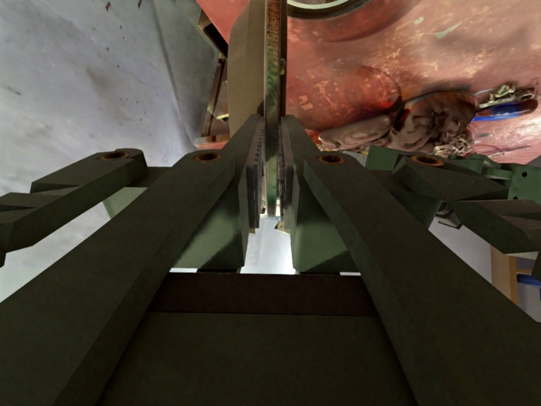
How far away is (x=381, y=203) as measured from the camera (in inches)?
1.23

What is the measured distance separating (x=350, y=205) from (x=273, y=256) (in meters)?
1.311

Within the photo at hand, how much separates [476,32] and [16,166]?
737 millimetres

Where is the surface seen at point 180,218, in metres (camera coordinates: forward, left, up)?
(0.028, 0.011, -0.002)

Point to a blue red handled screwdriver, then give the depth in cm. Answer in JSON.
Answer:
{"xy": [524, 109], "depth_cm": 34.5}

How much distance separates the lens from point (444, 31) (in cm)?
27.2

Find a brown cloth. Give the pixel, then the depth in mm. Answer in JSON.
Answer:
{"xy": [337, 138], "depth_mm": 486}

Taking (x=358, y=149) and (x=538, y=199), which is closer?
(x=538, y=199)

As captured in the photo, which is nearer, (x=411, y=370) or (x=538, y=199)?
(x=411, y=370)

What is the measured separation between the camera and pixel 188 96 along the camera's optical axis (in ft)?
2.372

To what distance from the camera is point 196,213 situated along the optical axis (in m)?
0.032

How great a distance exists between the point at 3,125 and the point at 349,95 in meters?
0.615

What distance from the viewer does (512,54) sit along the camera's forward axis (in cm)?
28.7

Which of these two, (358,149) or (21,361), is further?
(358,149)

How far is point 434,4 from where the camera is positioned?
0.806 feet

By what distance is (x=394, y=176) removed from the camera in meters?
0.048

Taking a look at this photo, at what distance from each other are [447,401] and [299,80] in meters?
0.439

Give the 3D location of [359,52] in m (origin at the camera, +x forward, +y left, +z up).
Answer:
(0.316, -0.128, 0.217)

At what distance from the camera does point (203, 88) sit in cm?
77.7
